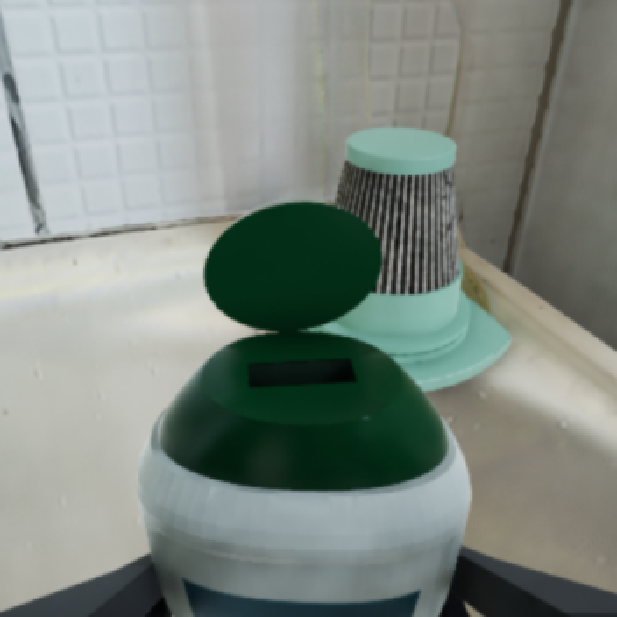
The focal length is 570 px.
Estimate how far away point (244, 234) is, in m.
0.121
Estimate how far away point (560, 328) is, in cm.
27.8
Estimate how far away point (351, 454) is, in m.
0.107
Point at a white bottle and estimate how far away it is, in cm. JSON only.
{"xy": [351, 496], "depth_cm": 11.0}
